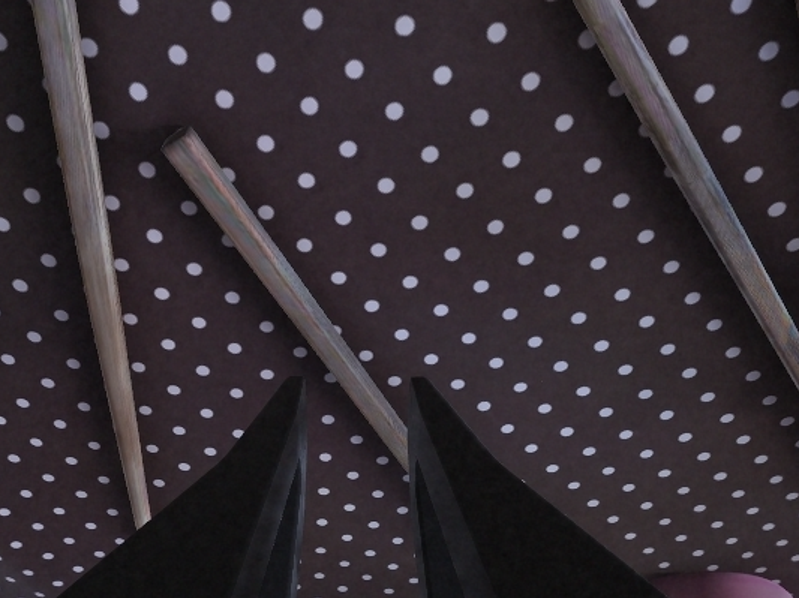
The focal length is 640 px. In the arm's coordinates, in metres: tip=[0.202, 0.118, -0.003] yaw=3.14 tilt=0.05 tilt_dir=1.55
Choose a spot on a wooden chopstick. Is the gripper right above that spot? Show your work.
Wooden chopstick: pixel (652, 89)
Spot straight below the gripper: (355, 270)
Offset right in the picture: about 0.056 m
Offset up in the picture: about 0.045 m
Picture right, in the arm's axes = (cos(yaw), sin(yaw)) = (cos(3.14), sin(3.14)) = (-1.000, 0.002)
Picture up, in the arm's axes = (-sin(yaw), cos(yaw)) = (-0.002, -1.000)
Move = offset right * picture right + offset up * picture up = 0.056 * (-1.000, 0.002) + 0.045 * (-0.002, -1.000) = (-0.056, -0.045) m
Goal = tip + move = (0.202, 0.118) + (-0.056, -0.045) = (0.146, 0.073) m
Length of the move = sqrt((-0.056)^2 + (-0.045)^2) = 0.072 m
Lined up (within 0.02 m)? 0.072 >= 0.02, so no
